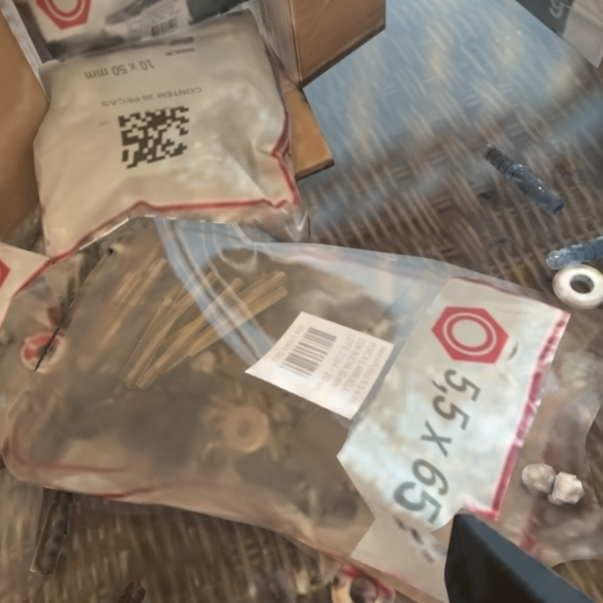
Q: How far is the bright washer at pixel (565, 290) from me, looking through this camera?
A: I'd estimate 326 mm.
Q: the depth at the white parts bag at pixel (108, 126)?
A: 323 mm, roughly.
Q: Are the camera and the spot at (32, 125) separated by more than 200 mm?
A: yes
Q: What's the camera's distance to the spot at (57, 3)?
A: The depth is 318 mm.
